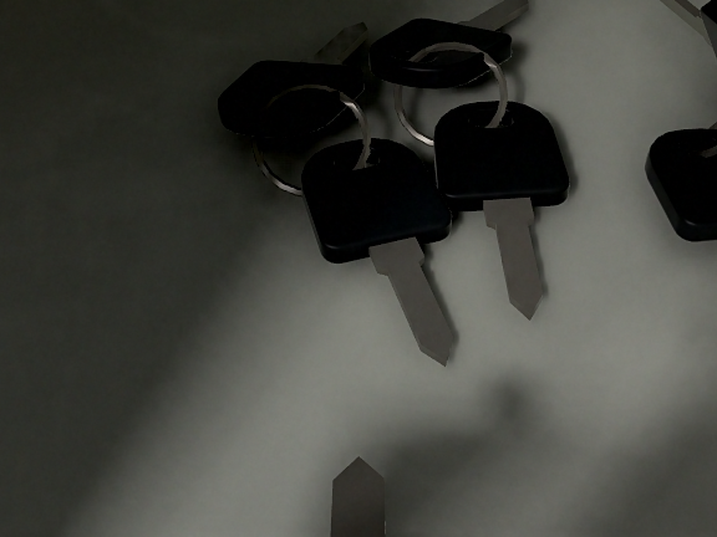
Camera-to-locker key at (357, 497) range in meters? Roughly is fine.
0.11 m

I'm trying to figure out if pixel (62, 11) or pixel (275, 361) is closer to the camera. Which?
pixel (275, 361)

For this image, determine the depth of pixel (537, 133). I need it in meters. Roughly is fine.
0.20 m

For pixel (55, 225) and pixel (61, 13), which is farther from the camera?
pixel (61, 13)

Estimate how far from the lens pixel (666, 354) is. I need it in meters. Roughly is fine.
0.18 m

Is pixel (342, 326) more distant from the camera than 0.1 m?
yes

